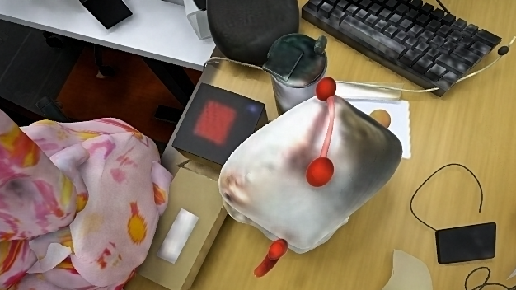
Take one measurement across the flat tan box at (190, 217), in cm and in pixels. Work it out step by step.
Physical size ≈ 16.2 cm
Opposite edges: (164, 286), (206, 176)
Size in pixels = √((206 − 164)² + (286 − 176)²) = 118 px
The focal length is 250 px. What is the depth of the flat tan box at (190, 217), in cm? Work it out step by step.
Distance = focal length × physical size ÷ size in pixels = 250 × 16.2 ÷ 118 = 34.3 cm
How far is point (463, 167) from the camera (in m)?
0.415
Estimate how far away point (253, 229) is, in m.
0.398
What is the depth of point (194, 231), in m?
0.353
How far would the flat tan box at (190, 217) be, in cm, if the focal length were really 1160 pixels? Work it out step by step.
Distance = focal length × physical size ÷ size in pixels = 1160 × 16.2 ÷ 118 = 159.3 cm
